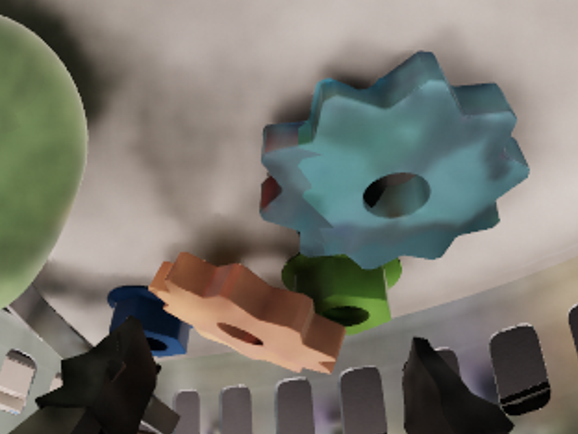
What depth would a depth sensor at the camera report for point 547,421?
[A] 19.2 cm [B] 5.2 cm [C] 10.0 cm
C
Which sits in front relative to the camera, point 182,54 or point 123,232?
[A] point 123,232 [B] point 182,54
B
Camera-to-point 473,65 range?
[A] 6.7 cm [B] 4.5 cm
A
